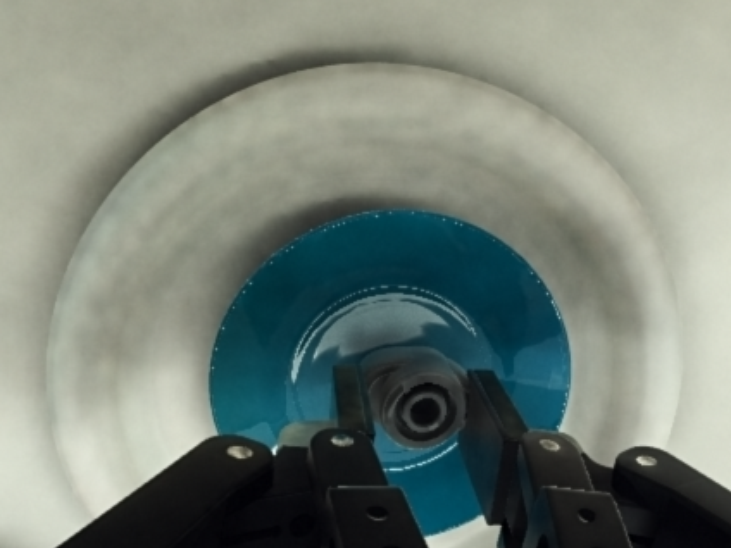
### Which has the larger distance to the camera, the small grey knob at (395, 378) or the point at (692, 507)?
small grey knob at (395, 378)

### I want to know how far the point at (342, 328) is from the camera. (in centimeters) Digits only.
18.8

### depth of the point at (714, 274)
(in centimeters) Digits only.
19.7

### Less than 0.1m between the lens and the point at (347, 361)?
no

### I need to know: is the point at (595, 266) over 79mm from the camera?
yes

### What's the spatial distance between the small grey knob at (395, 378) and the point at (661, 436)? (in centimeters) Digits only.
8.6

